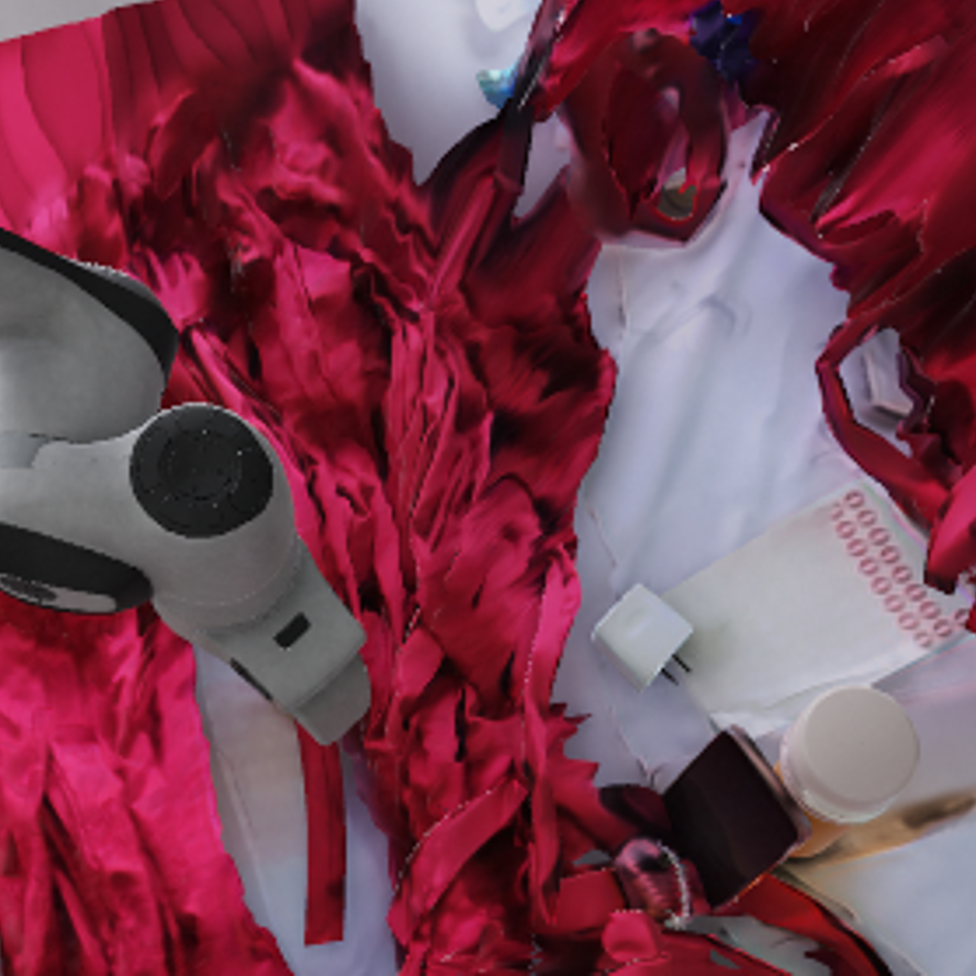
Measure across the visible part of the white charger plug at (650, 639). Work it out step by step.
Actual span ≈ 5.6 cm
Endpoints: (619, 671), (678, 612)
Apparent span = √((678 − 619)² + (671 − 612)²) = 83 px
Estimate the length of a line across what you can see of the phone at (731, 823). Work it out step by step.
Actual span ≈ 8.0 cm
Endpoints: (689, 763), (767, 873)
Apparent span = √((767 − 689)² + (873 − 763)²) = 135 px
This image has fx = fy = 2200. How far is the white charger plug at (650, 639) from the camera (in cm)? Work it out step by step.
Distance = focal length × actual span / apparent span = 2200 × 5.6 / 83 = 148.4 cm
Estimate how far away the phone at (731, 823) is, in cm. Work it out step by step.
Distance = focal length × actual span / apparent span = 2200 × 8.0 / 135 = 130.4 cm
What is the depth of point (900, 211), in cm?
153.6
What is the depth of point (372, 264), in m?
1.526
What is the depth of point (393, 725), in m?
1.419
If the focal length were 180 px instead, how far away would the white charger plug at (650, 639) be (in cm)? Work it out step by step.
Distance = focal length × actual span / apparent span = 180 × 5.6 / 83 = 12.1 cm
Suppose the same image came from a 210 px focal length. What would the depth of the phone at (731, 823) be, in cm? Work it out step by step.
Distance = focal length × actual span / apparent span = 210 × 8.0 / 135 = 12.4 cm
